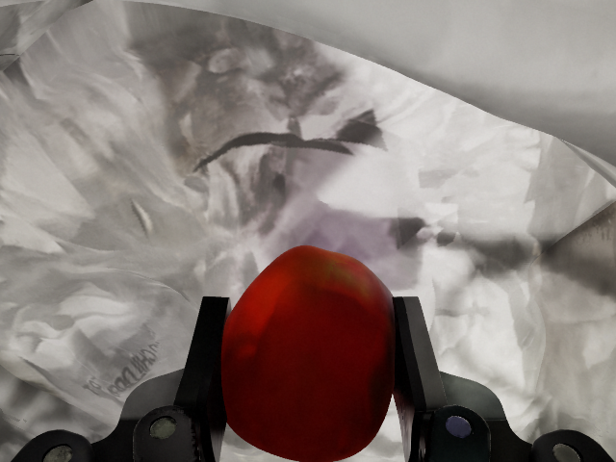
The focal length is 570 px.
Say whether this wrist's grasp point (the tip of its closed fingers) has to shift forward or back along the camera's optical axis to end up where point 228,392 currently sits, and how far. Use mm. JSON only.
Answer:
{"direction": "back", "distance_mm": 24}

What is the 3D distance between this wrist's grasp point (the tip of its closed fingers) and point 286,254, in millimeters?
28

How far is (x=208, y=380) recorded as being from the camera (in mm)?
123

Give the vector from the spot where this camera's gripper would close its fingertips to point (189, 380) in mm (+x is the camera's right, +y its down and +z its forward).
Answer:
(-27, 8, -33)

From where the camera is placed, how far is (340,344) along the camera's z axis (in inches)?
5.03

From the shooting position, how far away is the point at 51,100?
14.7 centimetres

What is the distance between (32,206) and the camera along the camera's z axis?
0.166 m

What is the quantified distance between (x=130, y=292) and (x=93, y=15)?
3.57 inches

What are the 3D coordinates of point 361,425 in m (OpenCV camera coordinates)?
(0.012, 0.044, 0.130)

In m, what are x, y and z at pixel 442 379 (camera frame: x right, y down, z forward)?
(0.030, 0.033, 0.129)

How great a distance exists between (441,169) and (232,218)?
63mm

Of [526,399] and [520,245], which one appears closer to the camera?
[520,245]

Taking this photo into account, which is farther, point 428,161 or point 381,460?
point 381,460

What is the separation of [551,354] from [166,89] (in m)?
0.155

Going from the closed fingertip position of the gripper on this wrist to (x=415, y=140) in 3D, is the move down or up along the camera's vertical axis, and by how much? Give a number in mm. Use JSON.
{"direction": "up", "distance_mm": 49}

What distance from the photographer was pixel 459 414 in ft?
0.371

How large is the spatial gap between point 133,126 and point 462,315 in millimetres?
121

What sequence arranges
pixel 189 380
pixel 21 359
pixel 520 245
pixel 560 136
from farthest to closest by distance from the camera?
pixel 21 359 → pixel 520 245 → pixel 189 380 → pixel 560 136

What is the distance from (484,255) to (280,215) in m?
0.065

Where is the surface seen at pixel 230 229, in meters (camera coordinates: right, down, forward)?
(-0.023, 0.000, 0.172)

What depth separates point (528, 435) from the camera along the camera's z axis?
0.226 metres

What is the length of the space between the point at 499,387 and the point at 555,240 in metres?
0.067

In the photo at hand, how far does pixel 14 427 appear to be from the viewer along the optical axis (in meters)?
0.210

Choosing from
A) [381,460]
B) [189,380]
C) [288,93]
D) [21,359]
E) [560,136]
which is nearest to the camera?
[560,136]

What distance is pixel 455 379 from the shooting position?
0.129 meters

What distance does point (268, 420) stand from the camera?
12.6 cm

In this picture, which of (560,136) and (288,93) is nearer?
(560,136)
